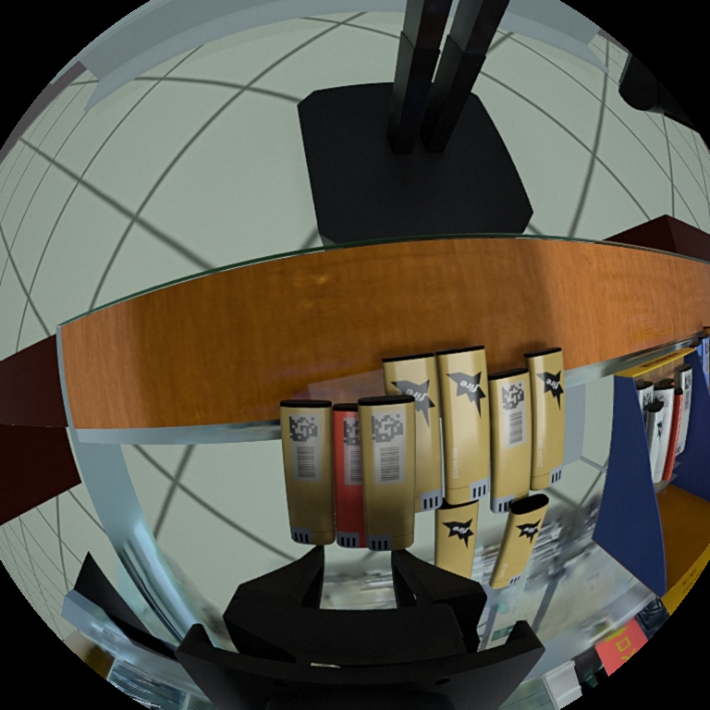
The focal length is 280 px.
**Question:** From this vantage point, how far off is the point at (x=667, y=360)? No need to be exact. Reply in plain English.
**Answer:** 12 cm or so.

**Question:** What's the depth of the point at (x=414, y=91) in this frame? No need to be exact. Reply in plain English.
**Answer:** The camera is 38 cm from the point at (x=414, y=91).

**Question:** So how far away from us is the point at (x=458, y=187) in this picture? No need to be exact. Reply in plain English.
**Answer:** It's roughly 62 cm from the lens.

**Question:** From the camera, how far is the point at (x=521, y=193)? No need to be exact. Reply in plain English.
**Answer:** I'd say 62 cm.

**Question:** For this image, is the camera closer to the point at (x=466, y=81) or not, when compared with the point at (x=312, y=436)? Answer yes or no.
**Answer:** no

